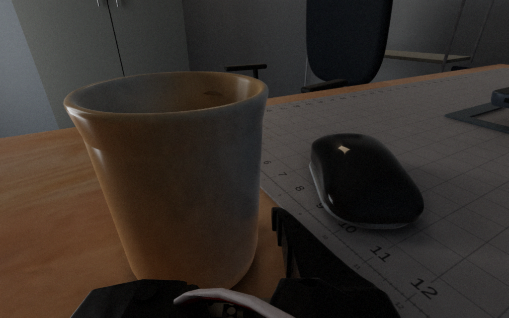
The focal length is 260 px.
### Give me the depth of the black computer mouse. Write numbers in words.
one hundred sixty-nine millimetres

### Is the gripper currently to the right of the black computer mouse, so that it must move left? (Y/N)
N

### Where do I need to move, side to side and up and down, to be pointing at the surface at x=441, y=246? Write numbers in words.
right: one hundred eighteen millimetres and down: twenty-nine millimetres

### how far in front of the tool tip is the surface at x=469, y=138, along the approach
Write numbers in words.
one hundred seventy millimetres

